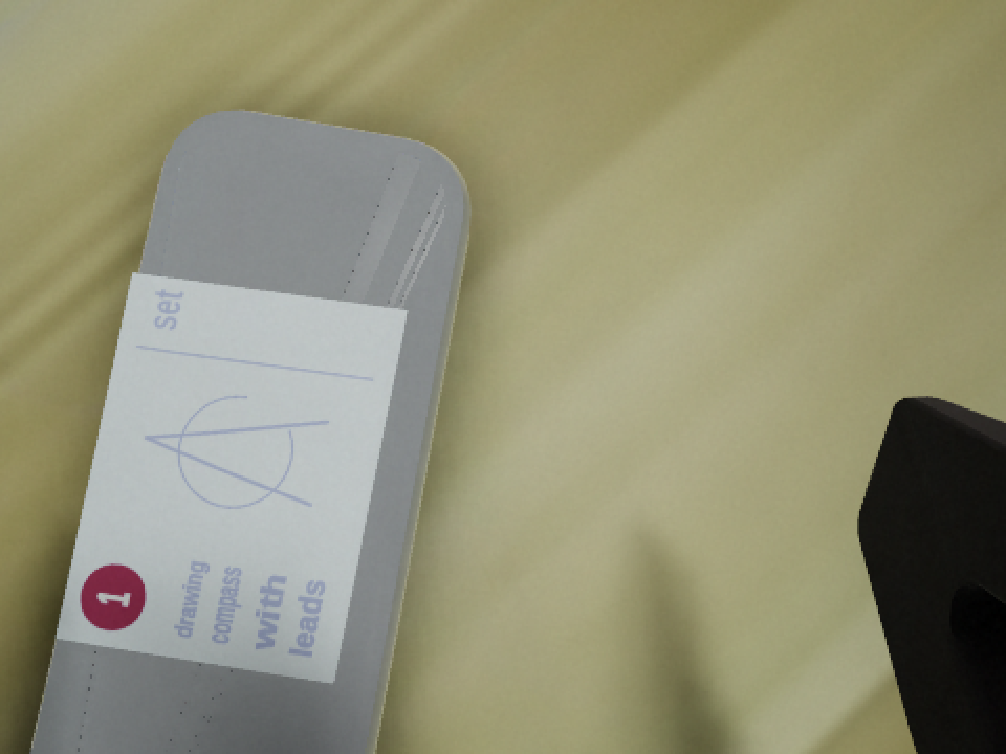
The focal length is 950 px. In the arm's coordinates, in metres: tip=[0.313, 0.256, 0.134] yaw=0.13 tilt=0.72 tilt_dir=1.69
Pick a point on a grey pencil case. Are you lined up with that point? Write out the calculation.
Grey pencil case: pixel (277, 574)
Going straight down, the gripper lands at: (410, 474)
Offset right in the image ≈ -0.017 m
Offset up in the image ≈ -0.013 m
Image right, in the arm's axes = (cos(yaw), sin(yaw)) = (cos(0.13), sin(0.13)) = (0.992, 0.130)
Image up, in the arm's axes = (-sin(yaw), cos(yaw)) = (-0.130, 0.992)
Move = offset right × image right + offset up × image up = -0.017 × (0.992, 0.130) + (-0.013) × (-0.130, 0.992) = (-0.015, -0.015) m
Goal = tip + move = (0.313, 0.256) + (-0.015, -0.015) = (0.298, 0.241) m
Length of the move = √((-0.015)² + (-0.015)²) = 0.021 m
Lined up (within 0.02 m)? 0.021 ≥ 0.02, so no
